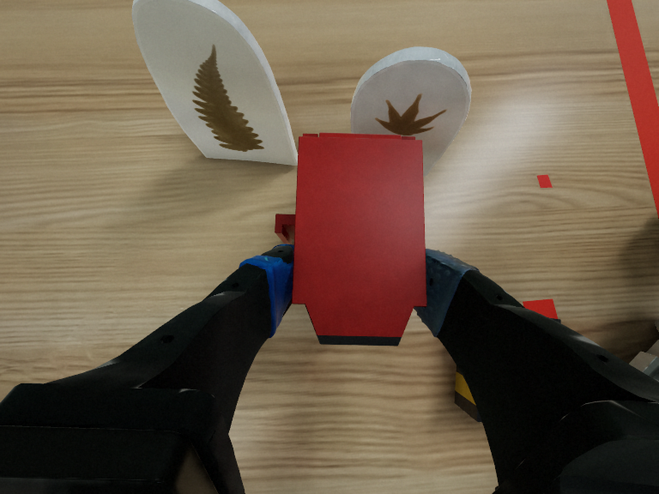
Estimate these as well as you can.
Please tell me the depth of the spot at pixel <362, 348> as seen from the camera. Give it in cm. 18.2 cm
i need the depth for the red container @ <366, 233>
Give it in cm. 10.2 cm
What's the range from the camera to the white plaque @ <196, 85>? Give it in cm. 13.4 cm
How far is the spot at pixel <336, 157> from me, looking through this camera? Give it in cm. 10.6 cm
How far from the camera would you say the spot at pixel <445, 398> is? Give it in cm. 17.8 cm
